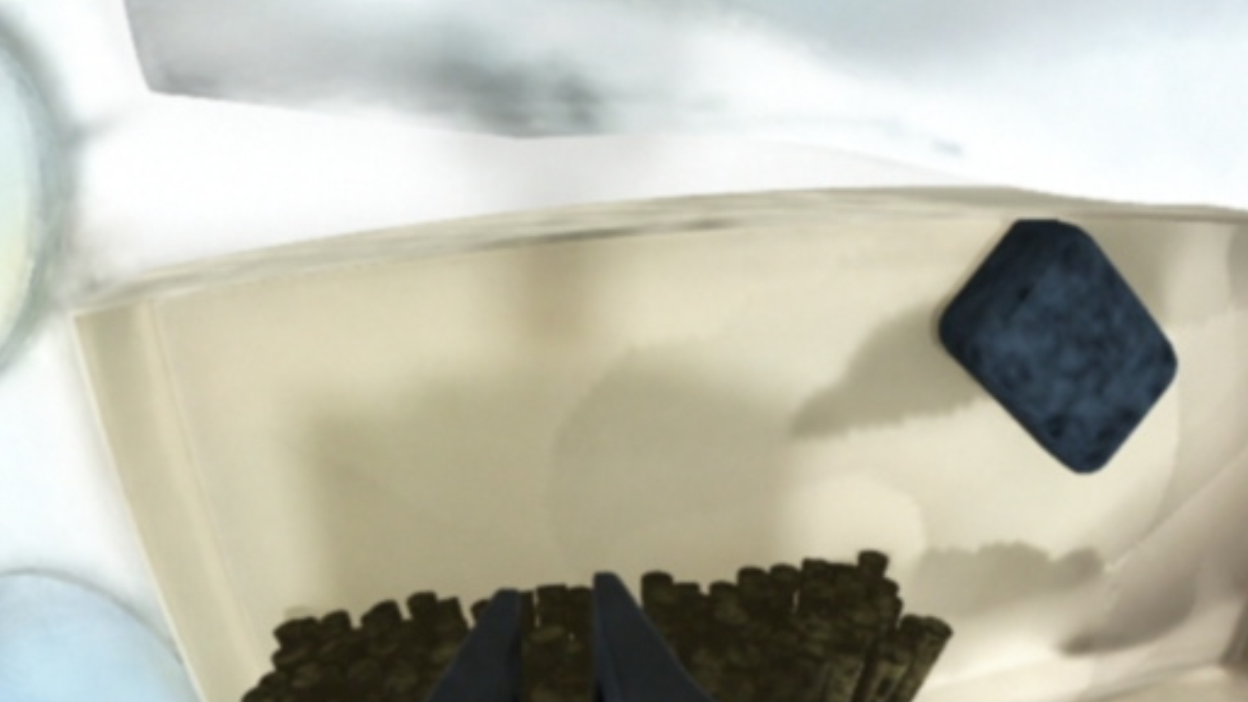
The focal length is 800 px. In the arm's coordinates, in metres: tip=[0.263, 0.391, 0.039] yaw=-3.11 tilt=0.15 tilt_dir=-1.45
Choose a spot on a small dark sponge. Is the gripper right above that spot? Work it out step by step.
Small dark sponge: at (1027, 310)
Spot straight below the gripper: (558, 438)
Error right in the picture ≈ 0.089 m
Error up in the picture ≈ 0.038 m
Picture right, in the arm's axes = (cos(yaw), sin(yaw)) = (cos(-3.11), sin(-3.11)) = (-1.000, -0.032)
Picture up, in the arm's axes = (-sin(yaw), cos(yaw)) = (0.032, -1.000)
Move = error right · picture right + error up · picture up = 0.089 · (-1.000, -0.032) + 0.038 · (0.032, -1.000) = (-0.088, -0.041) m
Target = tip + move = (0.263, 0.391) + (-0.088, -0.041) = (0.175, 0.350) m
Distance to move = √((-0.088)² + (-0.041)²) = 0.097 m
Lined up (within 0.02 m)? 0.097 ≥ 0.02, so no
